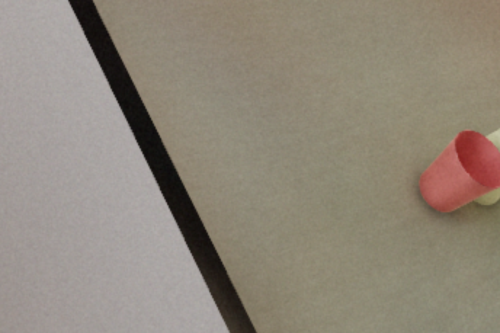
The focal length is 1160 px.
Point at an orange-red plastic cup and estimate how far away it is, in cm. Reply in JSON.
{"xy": [460, 185], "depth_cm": 131.4}
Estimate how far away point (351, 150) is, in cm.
134.3
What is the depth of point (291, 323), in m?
1.151
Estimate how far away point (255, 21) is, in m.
1.379
